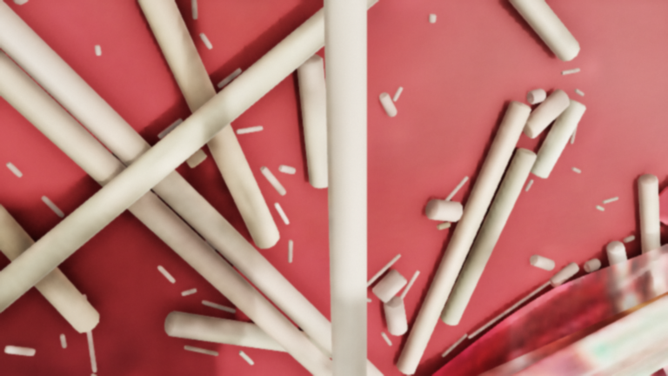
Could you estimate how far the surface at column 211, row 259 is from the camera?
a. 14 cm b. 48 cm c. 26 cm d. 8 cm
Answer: a. 14 cm
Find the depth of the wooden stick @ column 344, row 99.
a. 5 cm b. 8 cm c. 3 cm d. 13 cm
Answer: b. 8 cm
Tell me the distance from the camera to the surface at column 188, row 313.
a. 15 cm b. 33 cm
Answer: a. 15 cm
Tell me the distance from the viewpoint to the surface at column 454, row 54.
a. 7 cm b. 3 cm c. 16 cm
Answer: c. 16 cm
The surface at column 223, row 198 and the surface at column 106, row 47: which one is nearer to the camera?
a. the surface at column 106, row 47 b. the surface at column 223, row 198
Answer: a. the surface at column 106, row 47
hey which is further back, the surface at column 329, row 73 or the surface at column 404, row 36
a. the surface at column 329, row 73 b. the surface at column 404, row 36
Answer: b. the surface at column 404, row 36
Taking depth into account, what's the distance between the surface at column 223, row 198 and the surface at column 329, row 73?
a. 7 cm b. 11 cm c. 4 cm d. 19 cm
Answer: a. 7 cm
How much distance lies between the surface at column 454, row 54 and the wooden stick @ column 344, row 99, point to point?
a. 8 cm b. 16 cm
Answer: a. 8 cm
